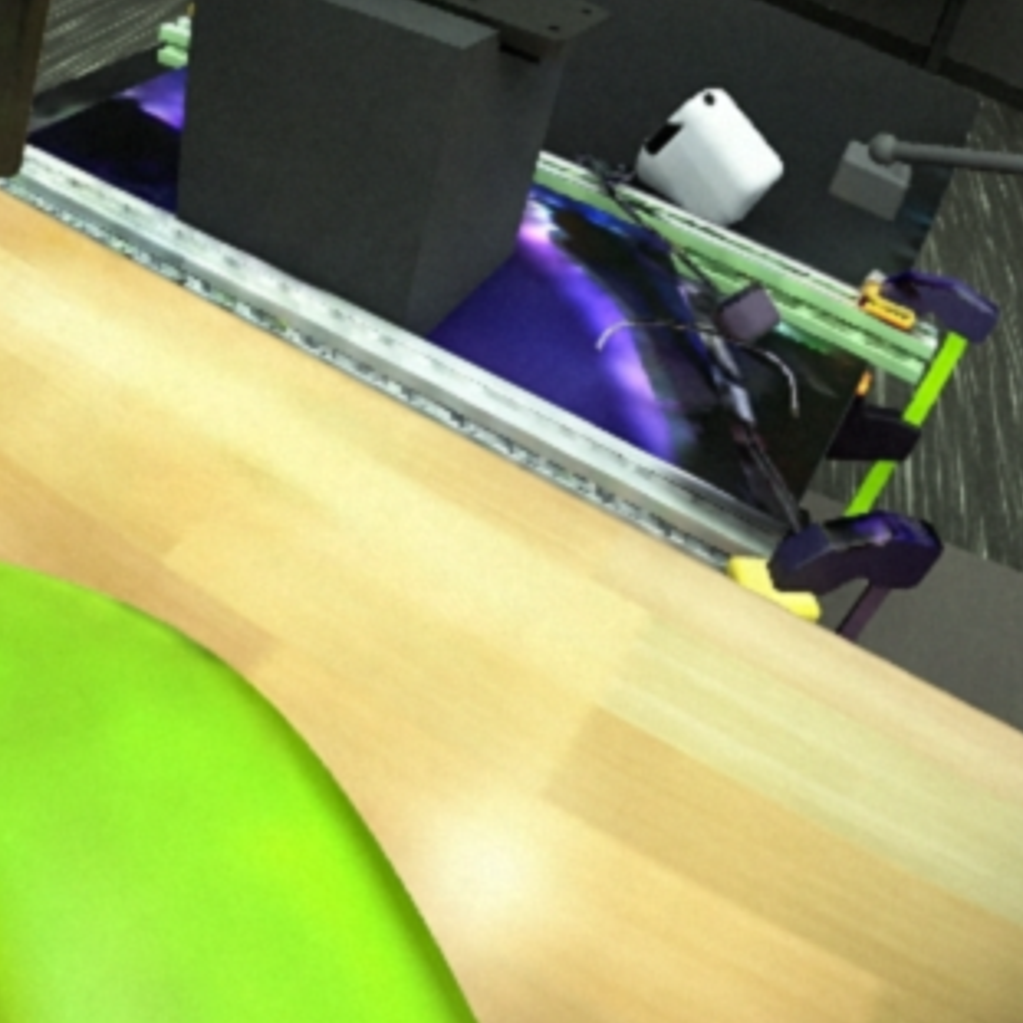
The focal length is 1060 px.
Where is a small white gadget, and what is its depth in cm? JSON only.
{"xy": [708, 146], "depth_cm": 69.3}
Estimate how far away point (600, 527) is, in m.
0.22
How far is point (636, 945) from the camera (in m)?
0.15
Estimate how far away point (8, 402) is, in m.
0.21
